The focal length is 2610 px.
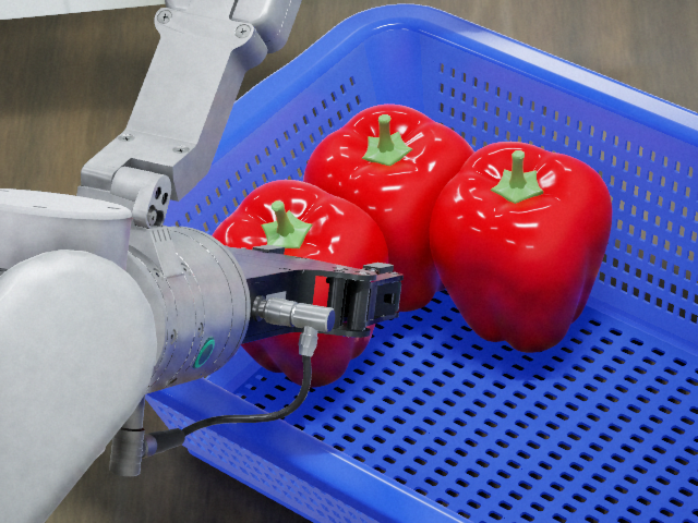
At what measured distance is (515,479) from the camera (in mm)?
1174

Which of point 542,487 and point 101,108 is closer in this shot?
point 542,487

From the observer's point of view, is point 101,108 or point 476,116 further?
point 101,108

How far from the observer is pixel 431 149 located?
121.1cm

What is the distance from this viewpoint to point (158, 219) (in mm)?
899

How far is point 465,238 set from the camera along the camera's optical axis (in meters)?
1.178

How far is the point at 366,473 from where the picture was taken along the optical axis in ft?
3.438

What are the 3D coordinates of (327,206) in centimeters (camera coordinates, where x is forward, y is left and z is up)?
(118.6, 1.0, 2.5)

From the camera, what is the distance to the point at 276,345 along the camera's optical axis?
118.3 centimetres

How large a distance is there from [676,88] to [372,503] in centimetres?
42.4

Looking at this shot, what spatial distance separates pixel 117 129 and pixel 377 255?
27.2cm

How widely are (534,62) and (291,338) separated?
181mm

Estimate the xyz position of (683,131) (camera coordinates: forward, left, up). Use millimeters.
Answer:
(1182, -151, 59)

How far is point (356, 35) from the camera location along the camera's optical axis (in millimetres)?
1265

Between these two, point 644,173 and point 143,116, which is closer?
point 143,116

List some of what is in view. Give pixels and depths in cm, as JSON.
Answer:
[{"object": "red pepper", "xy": [512, 216], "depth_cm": 117.0}, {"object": "blue plastic basket", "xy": [267, 463], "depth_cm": 114.3}]

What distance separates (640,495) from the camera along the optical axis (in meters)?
1.158

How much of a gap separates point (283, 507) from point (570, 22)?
375 mm
